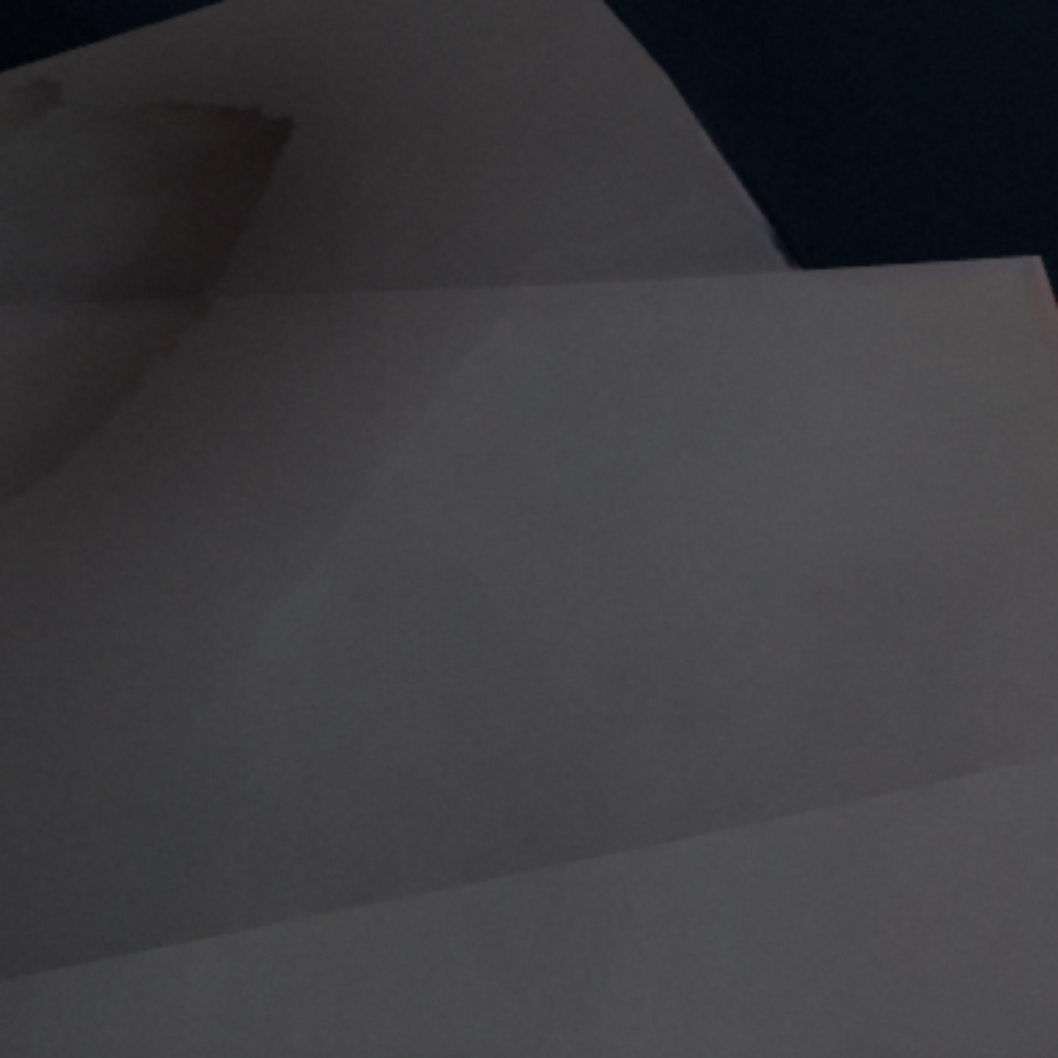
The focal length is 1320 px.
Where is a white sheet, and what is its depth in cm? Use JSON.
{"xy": [56, 754], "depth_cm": 10.6}
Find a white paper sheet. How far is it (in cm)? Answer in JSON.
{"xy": [361, 122], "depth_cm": 13.4}
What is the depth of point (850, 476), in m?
0.126
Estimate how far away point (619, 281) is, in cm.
13.2
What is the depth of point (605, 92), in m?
0.140
